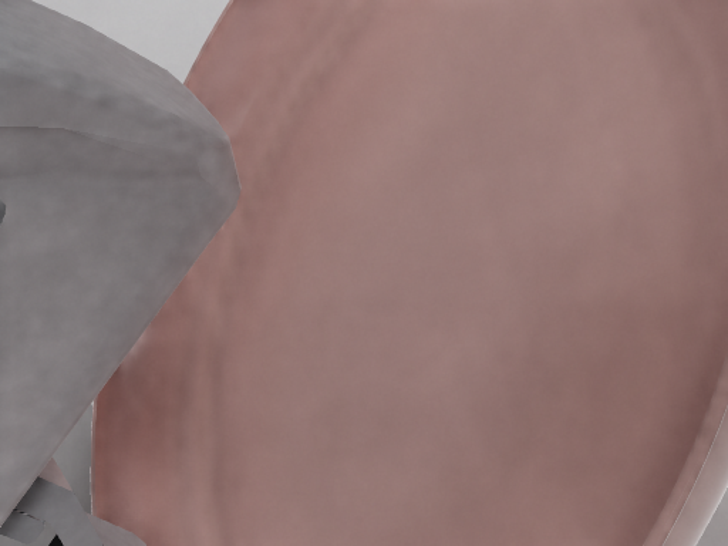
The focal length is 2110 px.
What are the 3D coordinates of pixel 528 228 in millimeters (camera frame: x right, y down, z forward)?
(31, -8, 394)

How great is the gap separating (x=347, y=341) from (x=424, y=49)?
6.3 centimetres

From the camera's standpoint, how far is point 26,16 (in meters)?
0.369

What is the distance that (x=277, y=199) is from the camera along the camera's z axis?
1.535 ft

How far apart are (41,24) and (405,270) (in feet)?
0.309

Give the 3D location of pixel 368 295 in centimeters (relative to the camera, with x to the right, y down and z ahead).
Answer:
(0.1, 0.4, 43.0)

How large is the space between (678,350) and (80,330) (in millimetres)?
106

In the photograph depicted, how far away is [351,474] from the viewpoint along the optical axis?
41.7cm

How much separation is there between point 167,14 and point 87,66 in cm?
26.5

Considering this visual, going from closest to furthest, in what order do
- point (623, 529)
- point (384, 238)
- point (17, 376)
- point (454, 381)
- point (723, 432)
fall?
point (723, 432)
point (623, 529)
point (17, 376)
point (454, 381)
point (384, 238)

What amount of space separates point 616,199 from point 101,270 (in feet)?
0.303

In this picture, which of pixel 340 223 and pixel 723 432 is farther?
pixel 340 223

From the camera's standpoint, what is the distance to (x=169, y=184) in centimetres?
36.8

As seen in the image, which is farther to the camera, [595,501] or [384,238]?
[384,238]

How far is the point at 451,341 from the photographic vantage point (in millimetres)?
403

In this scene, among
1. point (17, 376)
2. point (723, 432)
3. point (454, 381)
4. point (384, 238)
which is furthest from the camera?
point (384, 238)

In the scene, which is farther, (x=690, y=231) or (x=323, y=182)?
(x=323, y=182)

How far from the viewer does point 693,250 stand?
14.04 inches

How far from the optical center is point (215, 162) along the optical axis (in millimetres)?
371

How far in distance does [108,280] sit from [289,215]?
95 millimetres

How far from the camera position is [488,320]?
0.396m

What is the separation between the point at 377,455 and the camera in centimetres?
41.2

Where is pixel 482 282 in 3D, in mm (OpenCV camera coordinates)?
(23, 2, 401)
